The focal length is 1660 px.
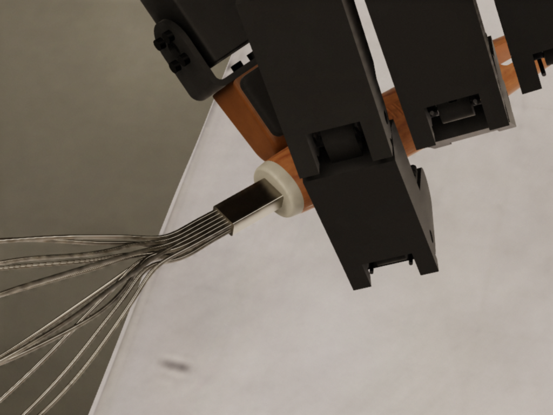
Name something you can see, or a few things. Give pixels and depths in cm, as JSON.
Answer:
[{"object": "whisk", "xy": [270, 191], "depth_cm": 48.9}]

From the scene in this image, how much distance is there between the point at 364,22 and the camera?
0.69 metres

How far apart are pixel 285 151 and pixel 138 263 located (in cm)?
6.2

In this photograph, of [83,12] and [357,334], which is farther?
[83,12]

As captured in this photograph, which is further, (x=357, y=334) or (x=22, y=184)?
(x=22, y=184)

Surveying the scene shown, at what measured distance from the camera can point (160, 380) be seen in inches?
22.05

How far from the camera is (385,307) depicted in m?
0.58

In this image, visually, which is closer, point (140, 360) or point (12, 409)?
point (140, 360)

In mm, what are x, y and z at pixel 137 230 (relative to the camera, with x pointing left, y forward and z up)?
(124, 1482, -21)

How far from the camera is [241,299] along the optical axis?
583 mm

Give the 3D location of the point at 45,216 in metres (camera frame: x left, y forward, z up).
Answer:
(0.209, 1.501, -0.008)

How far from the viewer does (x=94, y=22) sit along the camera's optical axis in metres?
1.69

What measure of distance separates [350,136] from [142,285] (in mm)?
79

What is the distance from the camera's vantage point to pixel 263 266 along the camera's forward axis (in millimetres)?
594

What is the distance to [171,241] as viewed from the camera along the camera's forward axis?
1.547 feet

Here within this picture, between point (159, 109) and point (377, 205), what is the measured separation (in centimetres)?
116.5

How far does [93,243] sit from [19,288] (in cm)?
4.0

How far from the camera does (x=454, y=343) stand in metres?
0.56
